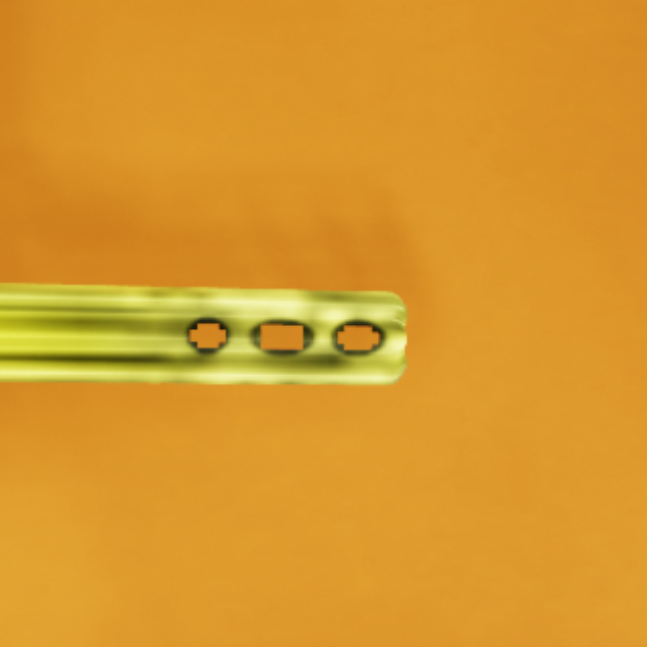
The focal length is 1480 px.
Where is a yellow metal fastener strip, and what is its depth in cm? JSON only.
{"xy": [153, 324], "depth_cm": 20.7}
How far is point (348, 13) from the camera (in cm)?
25.1
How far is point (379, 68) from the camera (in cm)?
25.3
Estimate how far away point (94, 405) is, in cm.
24.7
